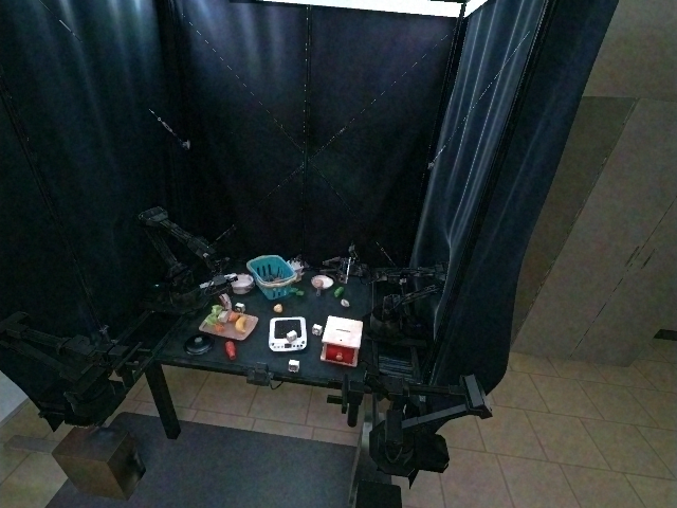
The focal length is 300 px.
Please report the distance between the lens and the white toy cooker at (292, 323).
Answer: I'd say 1.32 m.
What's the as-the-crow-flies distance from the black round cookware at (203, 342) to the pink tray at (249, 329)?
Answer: 0.18 m or so.
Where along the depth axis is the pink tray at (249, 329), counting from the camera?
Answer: It's roughly 1.30 m from the lens.
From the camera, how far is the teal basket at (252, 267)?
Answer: Approximately 1.56 m.
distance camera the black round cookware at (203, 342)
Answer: The depth is 1.21 m.
